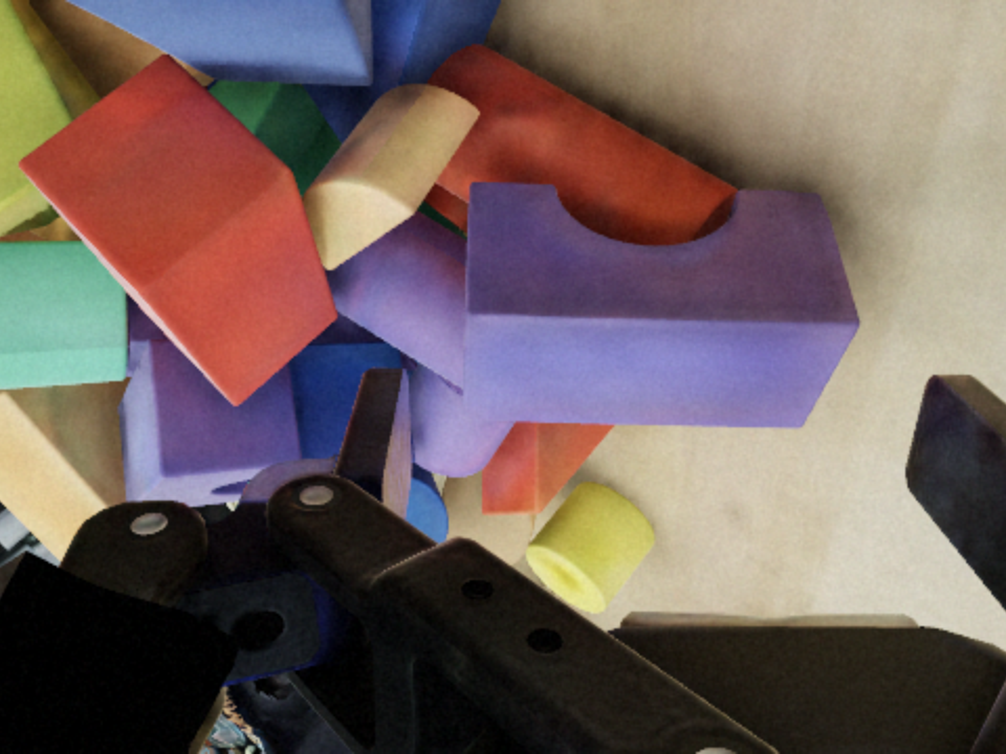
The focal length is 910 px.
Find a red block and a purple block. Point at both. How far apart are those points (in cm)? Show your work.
Red block: pixel (128, 170), depth ≈ 16.9 cm
Purple block: pixel (648, 352), depth ≈ 18.1 cm
Offset across the image ≈ 10.5 cm
Depth offset = 18.1 − 16.9 = 1.2 cm
Distance = √(offset across the image² + depth offset²) = √(10.5² + 1.2²) = 10.6 cm
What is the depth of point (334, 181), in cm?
18.8
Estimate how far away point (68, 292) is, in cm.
22.2
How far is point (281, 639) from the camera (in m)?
0.108
